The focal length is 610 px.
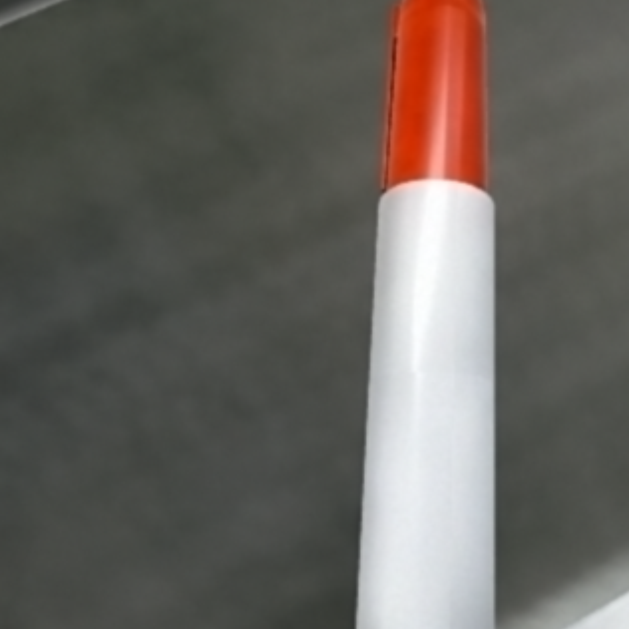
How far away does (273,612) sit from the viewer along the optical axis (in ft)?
1.61

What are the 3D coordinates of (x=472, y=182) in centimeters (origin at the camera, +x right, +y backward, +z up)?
(2.6, -9.4, 2.1)

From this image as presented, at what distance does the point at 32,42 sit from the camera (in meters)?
0.41

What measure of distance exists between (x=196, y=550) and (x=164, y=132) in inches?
11.35

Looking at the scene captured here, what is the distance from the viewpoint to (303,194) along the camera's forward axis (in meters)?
0.42

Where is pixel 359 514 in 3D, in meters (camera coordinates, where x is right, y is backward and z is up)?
(0.042, -0.470, -0.146)

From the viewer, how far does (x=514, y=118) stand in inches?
15.59

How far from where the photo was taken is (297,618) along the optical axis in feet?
1.61

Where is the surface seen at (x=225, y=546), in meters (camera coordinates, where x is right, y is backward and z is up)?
(-0.051, -0.480, -0.163)

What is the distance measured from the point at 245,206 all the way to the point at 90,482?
0.21 meters

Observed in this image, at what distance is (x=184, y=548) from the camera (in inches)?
18.95

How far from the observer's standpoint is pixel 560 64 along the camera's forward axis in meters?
0.39

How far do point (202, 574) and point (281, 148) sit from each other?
306mm

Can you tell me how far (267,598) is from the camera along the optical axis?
489mm

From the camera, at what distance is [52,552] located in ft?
1.59
